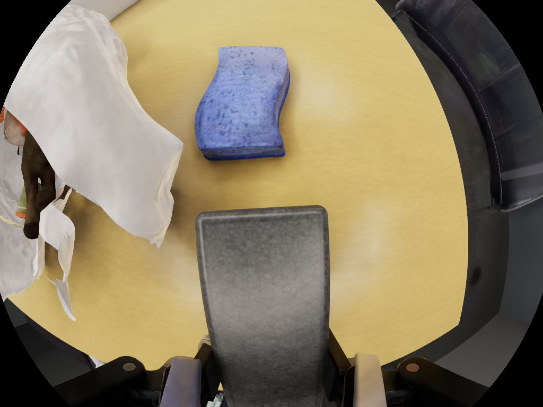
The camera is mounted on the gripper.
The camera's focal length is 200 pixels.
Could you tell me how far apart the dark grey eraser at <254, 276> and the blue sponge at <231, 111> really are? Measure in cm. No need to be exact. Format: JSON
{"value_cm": 12}

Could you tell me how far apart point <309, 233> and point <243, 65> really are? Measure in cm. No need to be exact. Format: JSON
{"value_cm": 15}

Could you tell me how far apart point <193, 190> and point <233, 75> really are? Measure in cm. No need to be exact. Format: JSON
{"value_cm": 10}

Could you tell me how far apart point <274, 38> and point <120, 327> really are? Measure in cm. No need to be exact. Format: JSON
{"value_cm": 37}

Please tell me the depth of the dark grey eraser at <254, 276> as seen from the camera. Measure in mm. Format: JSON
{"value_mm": 65}

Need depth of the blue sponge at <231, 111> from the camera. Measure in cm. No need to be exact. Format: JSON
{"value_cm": 14}

